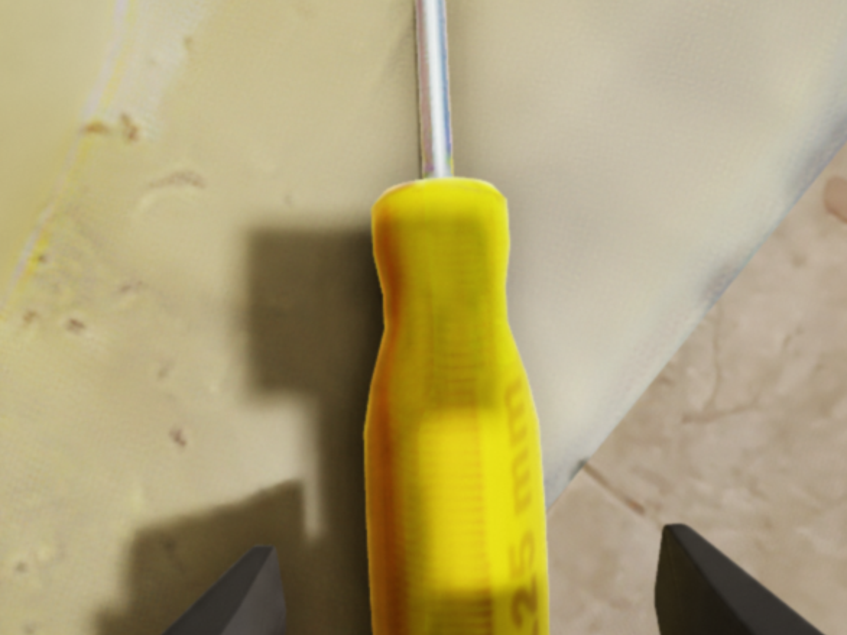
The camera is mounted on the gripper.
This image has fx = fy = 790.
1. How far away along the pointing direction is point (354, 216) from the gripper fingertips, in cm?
6.6 centimetres ahead.
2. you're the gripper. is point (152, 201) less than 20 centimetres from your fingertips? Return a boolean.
true
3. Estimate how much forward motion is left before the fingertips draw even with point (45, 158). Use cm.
Something like 7.4 centimetres.
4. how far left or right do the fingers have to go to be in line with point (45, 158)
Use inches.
3.2 inches left, roughly.
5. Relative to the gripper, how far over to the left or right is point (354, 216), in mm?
I'd say 20 millimetres left.
